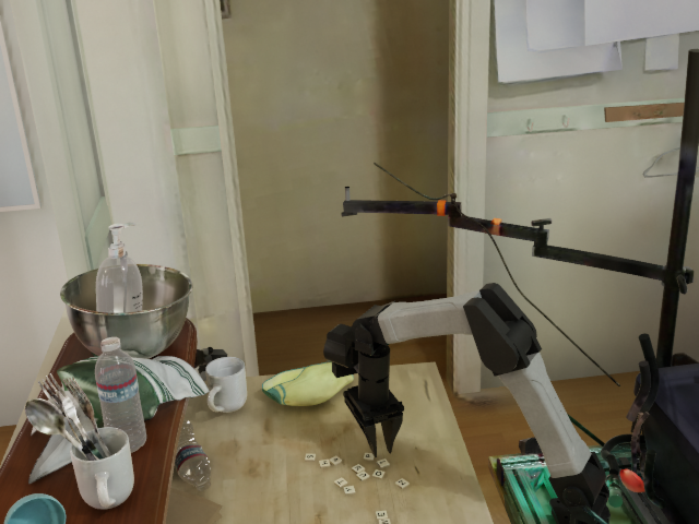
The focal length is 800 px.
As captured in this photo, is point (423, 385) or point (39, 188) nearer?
point (423, 385)

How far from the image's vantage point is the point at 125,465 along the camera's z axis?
3.844 feet

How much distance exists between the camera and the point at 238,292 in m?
3.015

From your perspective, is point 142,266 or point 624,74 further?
point 624,74

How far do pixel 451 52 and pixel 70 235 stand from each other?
1531 millimetres

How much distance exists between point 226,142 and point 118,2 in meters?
0.583

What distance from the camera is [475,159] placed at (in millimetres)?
2930

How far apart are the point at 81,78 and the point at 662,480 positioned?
171.3 centimetres

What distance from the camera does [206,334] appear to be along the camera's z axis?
3091 millimetres

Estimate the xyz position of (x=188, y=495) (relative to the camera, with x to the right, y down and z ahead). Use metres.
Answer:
(-0.293, 0.424, 1.447)

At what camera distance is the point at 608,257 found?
5.036ft

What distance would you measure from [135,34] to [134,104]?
0.242 metres

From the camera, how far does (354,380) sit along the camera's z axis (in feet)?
5.844

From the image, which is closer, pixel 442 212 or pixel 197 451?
pixel 197 451

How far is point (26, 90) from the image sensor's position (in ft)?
9.043

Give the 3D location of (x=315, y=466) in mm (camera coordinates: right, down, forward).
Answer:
(-65, 388, 1511)

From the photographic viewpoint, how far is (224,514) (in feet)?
4.593
